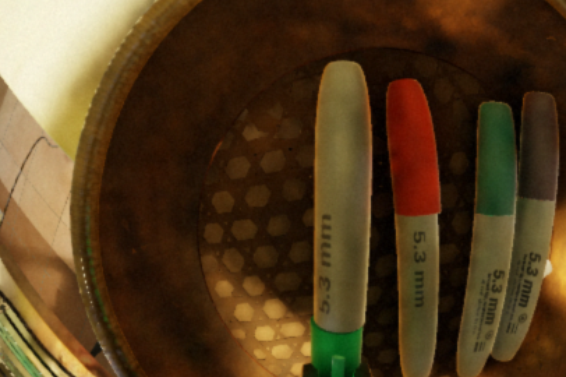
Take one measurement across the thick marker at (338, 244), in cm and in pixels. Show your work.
True size: about 1.6 cm
Endpoints: (315, 244), (369, 245)
Size in pixels = sqrt((369 - 315)^2 + (245 - 244)^2) = 54 px
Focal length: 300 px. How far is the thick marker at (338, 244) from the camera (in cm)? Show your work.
Depth = focal length * true size / size in pixels = 300 * 1.6 / 54 = 8.9 cm
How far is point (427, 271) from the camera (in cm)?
11.2
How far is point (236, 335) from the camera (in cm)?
13.6
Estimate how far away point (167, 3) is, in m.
0.063
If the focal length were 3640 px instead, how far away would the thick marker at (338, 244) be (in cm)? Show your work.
Depth = focal length * true size / size in pixels = 3640 * 1.6 / 54 = 107.9 cm
